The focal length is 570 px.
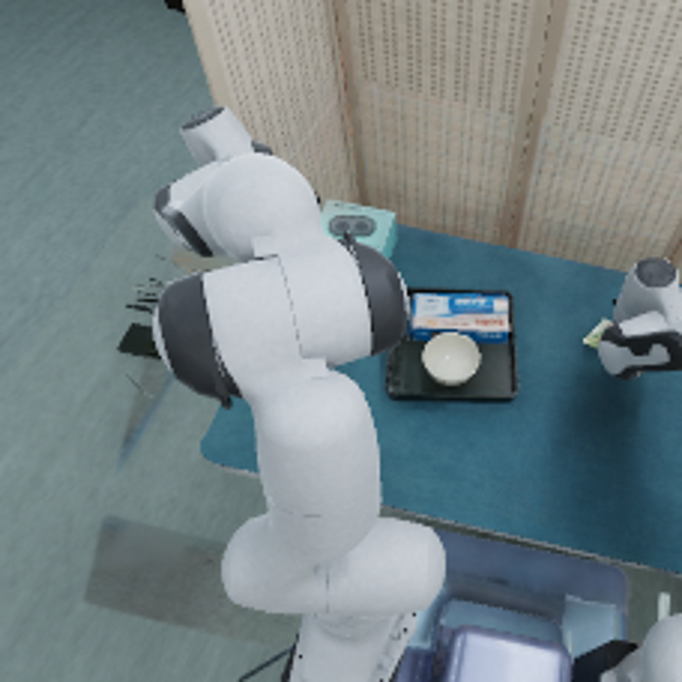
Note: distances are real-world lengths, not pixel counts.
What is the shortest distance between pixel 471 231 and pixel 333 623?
4.304ft

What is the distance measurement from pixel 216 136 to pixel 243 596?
1.966 ft

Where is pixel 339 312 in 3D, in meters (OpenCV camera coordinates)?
(0.004, -0.025, 0.512)

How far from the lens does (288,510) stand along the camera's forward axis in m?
0.543

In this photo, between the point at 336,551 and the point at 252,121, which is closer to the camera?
the point at 336,551

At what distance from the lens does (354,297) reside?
516mm

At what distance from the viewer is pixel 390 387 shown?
4.019ft

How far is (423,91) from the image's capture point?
57.66 inches

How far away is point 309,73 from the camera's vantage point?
1.399 metres

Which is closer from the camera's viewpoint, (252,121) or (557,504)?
(557,504)

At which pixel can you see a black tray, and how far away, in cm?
(501, 357), 123.0 cm

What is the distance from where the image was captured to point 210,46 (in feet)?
3.518

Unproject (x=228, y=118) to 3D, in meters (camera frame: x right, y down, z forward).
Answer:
(-0.145, -0.316, 0.882)

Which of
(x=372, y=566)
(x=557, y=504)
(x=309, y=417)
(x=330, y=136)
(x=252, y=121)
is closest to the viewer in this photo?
(x=309, y=417)

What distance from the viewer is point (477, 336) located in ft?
4.074

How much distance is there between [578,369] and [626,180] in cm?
58.6

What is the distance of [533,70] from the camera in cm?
127.0

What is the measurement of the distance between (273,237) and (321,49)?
41.54 inches
